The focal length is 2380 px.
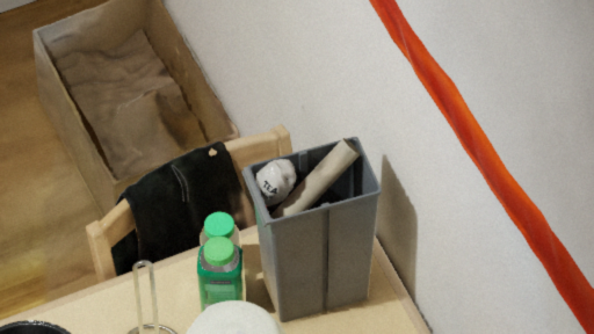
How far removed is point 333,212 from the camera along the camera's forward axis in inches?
174.17

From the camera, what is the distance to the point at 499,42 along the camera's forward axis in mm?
3736

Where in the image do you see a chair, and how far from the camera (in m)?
(114, 223), 4.713 m

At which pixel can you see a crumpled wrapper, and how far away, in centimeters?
(280, 183), 442.5 centimeters

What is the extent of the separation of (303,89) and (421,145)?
0.680m

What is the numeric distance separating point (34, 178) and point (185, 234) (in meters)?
1.133

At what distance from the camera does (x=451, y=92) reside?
404.5 centimetres

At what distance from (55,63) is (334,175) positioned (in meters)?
1.647

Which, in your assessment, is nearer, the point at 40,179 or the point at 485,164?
the point at 485,164

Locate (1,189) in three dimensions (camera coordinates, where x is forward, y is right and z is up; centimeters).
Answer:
(587.3, -72.8, -5.6)

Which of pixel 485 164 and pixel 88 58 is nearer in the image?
pixel 485 164

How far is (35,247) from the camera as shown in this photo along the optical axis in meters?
5.761

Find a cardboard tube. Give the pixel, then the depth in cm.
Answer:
[306,200], 447.6 cm

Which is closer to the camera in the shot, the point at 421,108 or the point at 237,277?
the point at 421,108

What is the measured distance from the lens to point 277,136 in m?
4.832

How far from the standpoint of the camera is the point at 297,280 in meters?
4.562

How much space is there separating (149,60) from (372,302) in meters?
1.435

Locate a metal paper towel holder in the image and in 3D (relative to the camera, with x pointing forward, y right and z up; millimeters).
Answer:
[140,327], at (4541, -297, -306)

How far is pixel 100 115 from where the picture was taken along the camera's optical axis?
18.940 feet

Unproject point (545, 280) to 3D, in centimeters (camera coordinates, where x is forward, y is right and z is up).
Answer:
(394.6, 41.2, -18.7)

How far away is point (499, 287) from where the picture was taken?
419.1 cm
